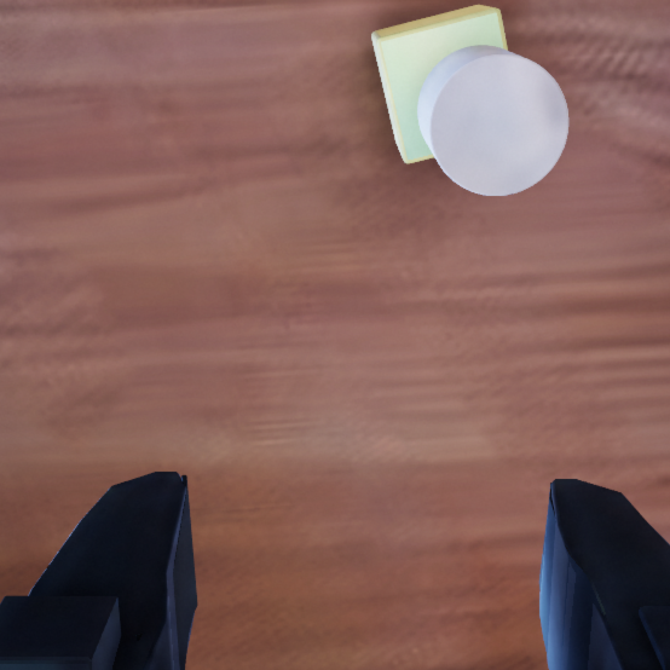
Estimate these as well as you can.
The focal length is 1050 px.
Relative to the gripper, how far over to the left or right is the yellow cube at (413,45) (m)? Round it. Roughly 0.01 m right.
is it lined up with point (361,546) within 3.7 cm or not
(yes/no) no
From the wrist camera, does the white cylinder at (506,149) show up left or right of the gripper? It's right for the white cylinder at (506,149).
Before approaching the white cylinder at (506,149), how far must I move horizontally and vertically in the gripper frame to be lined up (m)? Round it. Move the gripper 0.03 m right and 0.05 m up.
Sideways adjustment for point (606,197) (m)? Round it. From here, 0.07 m right.
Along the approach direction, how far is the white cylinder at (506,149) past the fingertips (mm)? Something like 77 mm.
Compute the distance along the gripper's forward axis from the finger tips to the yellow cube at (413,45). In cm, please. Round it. Close to 11 cm.
